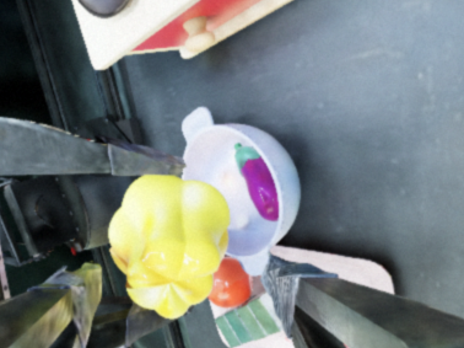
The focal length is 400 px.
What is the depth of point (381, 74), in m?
0.272
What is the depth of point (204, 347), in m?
0.563
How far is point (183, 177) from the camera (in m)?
0.389
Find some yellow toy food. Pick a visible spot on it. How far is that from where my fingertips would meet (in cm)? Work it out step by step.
Where the fingertips would meet: at (182, 267), depth ~ 14.8 cm
Yellow toy food: at (184, 296), depth ~ 13.9 cm
Ahead = object depth - fingertip depth = 13.9 - 14.8 = -0.9 cm
Right of the fingertips ~ 0.1 cm
Down from the fingertips ~ 1.0 cm
Total distance = sqrt(ahead**2 + right**2 + down**2) = sqrt((-0.9)**2 + 0.1**2 + 1.0**2) = 1.3 cm
